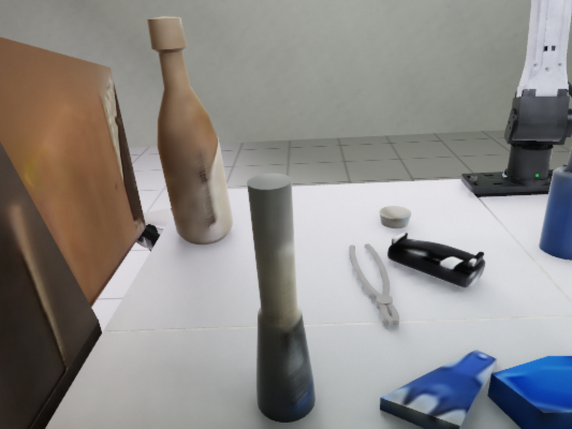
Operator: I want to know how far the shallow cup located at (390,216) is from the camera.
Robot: Approx. 66.8 cm
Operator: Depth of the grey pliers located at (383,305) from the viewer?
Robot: Approx. 49.1 cm
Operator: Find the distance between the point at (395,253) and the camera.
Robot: Approx. 56.8 cm
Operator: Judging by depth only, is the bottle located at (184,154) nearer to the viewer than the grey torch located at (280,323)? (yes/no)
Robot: No
